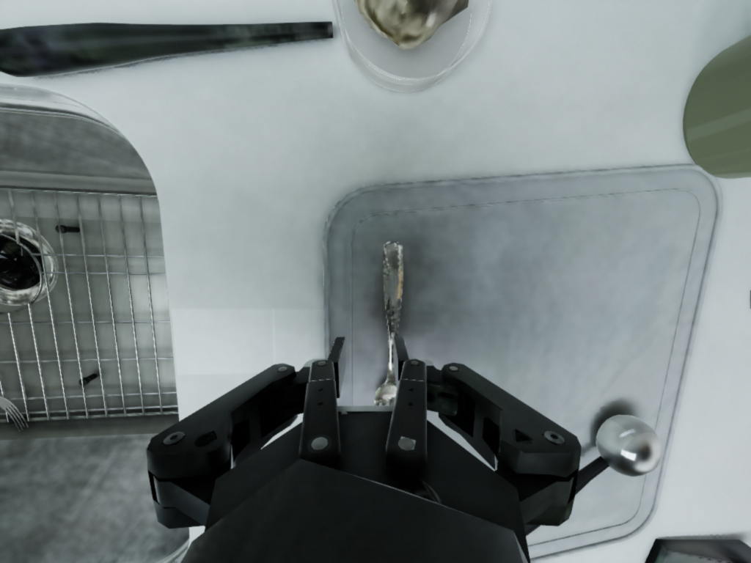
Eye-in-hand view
How close are the fingertips to the surface at (428, 164), distance-wise?
Options: 7.3 cm | 14.8 cm
14.8 cm
Measure the gap from the fingertips to the surface at (590, 15).
Options: 30.5 cm | 48.3 cm
30.5 cm
What's the depth to the surface at (642, 380)?
Options: 124.9 cm | 274.4 cm | 25.9 cm | 56.9 cm
25.9 cm
How far must I translate sideways so my jaws align with the surface at (642, 380)?
Options: right by 27.1 cm | left by 27.1 cm
right by 27.1 cm
What vertical offset, in the gripper frame, lies between the surface at (642, 380) and the gripper's approach axis?
Options: down by 6.5 cm | up by 6.5 cm
down by 6.5 cm
